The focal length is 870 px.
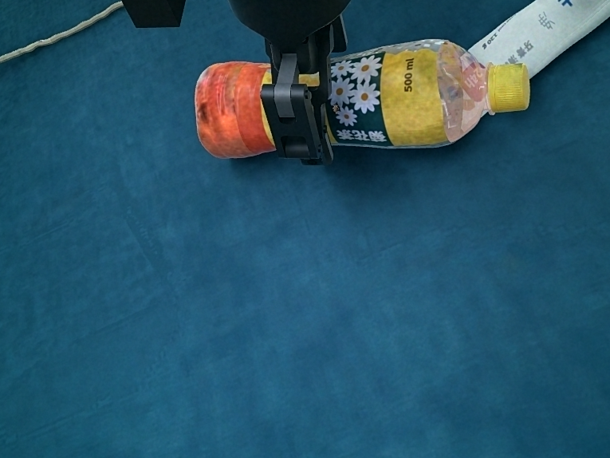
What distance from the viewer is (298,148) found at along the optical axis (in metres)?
0.514

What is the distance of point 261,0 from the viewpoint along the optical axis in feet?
1.477

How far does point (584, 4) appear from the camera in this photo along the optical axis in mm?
558

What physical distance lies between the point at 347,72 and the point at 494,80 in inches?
3.62

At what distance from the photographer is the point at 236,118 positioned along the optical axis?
58.0 centimetres

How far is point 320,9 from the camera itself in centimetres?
46.1

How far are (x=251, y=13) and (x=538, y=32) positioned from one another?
208mm

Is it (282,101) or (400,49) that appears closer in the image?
(282,101)

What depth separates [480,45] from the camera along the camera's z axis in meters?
0.586

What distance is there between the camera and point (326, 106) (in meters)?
0.555

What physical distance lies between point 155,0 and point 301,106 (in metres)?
0.095

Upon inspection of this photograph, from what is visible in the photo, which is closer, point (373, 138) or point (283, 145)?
point (283, 145)

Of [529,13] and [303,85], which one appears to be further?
[529,13]

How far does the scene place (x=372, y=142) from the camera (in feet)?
1.833

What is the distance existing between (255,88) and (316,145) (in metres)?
0.087

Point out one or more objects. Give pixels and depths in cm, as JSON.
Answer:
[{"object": "plastic drink bottle", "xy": [433, 96], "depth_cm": 52.3}, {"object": "beige cord", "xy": [84, 24], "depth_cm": 76.2}]

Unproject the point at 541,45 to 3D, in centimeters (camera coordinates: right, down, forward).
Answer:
(15.3, -11.9, 56.4)

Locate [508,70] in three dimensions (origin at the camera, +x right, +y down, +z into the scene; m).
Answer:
(0.123, -0.096, 0.525)
